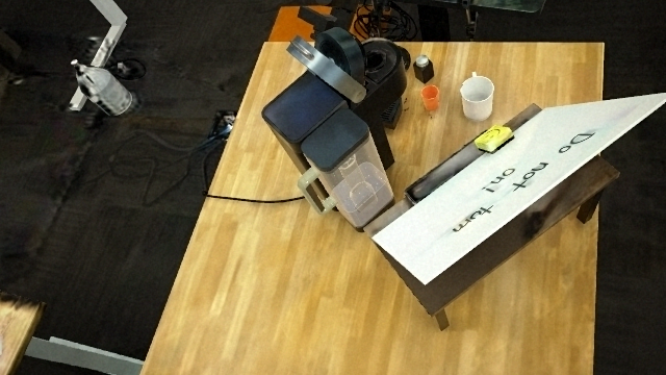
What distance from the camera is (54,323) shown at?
2140 mm

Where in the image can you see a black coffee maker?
(295, 119)

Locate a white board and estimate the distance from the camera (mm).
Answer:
(567, 149), 685 mm

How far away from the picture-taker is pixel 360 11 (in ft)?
8.14

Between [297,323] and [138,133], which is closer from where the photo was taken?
[297,323]

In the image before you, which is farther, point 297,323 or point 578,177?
point 297,323

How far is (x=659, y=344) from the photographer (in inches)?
59.83

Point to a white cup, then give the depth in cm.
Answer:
[475,104], 112.1 cm

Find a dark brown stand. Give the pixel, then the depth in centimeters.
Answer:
(449, 170), 92.1 centimeters

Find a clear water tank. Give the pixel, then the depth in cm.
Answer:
(369, 189), 101.6 cm

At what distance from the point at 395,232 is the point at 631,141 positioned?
4.619 ft

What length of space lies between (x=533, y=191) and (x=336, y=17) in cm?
70.6

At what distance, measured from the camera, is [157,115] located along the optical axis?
2.54 metres

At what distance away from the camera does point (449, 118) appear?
120.9 centimetres

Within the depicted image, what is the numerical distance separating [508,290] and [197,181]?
1618 millimetres

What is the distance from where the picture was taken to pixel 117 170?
2.44 meters

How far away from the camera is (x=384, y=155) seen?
1140mm

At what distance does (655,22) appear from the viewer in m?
2.02

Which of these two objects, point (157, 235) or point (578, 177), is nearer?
point (578, 177)

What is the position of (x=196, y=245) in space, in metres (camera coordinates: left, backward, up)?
(0.337, -1.240, -0.142)

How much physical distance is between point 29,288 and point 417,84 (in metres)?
1.99

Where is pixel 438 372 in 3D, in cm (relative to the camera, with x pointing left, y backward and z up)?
(-20.2, -96.2, -35.3)

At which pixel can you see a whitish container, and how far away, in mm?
(88, 75), 2418 mm
